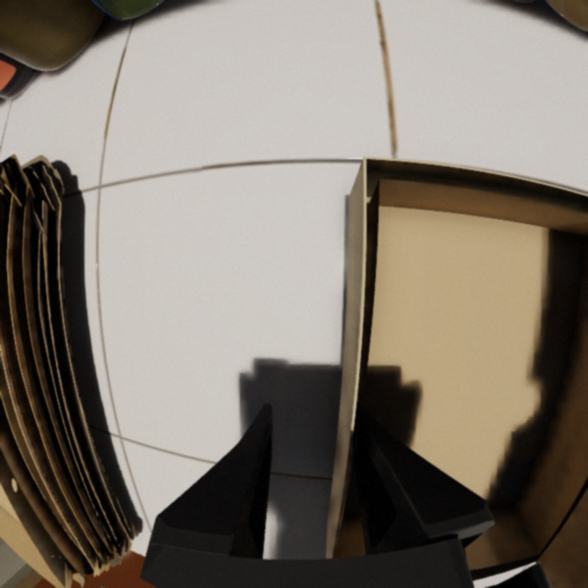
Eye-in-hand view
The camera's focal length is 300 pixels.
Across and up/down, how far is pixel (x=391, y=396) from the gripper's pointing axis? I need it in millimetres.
48 right; 20 down
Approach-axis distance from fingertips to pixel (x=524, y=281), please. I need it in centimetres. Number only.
3.7
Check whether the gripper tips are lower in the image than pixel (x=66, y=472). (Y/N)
N.
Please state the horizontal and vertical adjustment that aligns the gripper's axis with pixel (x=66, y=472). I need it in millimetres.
220 left; 132 down
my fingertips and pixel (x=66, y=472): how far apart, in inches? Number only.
10.1
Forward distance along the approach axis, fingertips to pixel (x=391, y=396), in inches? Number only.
1.1
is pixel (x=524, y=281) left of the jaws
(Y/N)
N.
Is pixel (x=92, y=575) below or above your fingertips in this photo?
Below.
